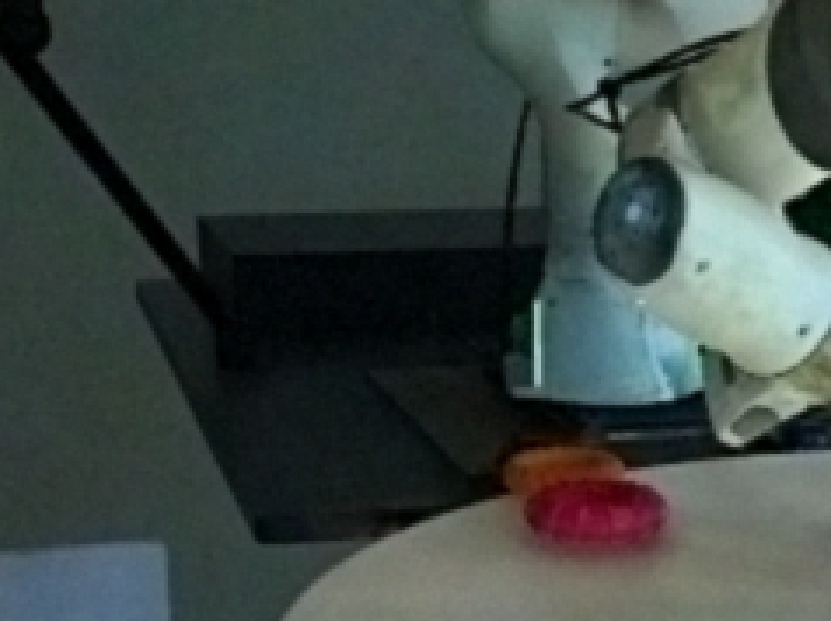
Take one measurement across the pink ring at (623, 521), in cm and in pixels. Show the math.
True span ≈ 9.7 cm
Edge pixels: (523, 511), (669, 511)
Span in pixels = 669 - 523 = 146 px
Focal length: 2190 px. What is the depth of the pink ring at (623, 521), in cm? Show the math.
Distance = focal length * true span / span in pixels = 2190 * 9.7 / 146 = 145.5 cm
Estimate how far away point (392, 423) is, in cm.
200.3
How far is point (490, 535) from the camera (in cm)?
146.9
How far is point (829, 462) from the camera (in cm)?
167.8
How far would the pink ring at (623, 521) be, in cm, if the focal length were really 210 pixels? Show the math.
Distance = focal length * true span / span in pixels = 210 * 9.7 / 146 = 14.0 cm
